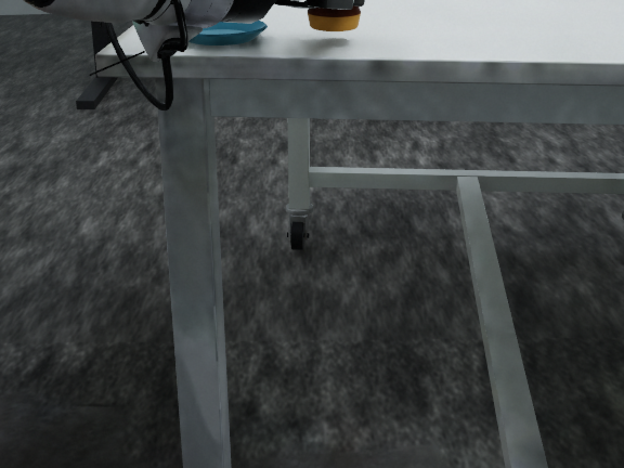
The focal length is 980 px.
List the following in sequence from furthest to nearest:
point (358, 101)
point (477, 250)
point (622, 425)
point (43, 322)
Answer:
point (43, 322), point (477, 250), point (622, 425), point (358, 101)

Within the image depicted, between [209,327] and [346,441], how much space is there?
0.70 meters

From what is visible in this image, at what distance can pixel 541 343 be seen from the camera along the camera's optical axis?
2.05m

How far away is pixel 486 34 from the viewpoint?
3.376 feet

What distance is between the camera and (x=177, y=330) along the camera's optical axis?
1.11 m

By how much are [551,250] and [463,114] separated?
1557 mm

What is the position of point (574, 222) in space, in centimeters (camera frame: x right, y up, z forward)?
(71.9, 3.1, 267.5)

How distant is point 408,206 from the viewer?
2793 millimetres

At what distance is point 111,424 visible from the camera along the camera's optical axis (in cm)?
179.3

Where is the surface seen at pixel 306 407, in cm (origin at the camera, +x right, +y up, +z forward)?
(-1.1, -32.4, 183.7)

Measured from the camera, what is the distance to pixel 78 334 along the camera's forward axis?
2107 mm

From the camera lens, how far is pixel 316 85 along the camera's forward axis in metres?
1.02

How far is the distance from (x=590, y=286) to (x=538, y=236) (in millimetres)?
308

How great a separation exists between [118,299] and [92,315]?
0.09 metres

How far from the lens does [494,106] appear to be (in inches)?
39.97

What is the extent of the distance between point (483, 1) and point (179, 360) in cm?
57.2

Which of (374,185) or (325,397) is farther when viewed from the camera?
(374,185)

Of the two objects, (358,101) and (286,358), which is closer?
(358,101)

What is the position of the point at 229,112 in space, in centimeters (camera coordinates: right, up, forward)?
(-8.7, 12.8, 103.9)

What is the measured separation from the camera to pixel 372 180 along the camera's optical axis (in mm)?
2448

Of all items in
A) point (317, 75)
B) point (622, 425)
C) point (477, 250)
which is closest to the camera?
point (317, 75)

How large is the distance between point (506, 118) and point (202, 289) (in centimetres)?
37.8

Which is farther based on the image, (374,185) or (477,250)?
(374,185)
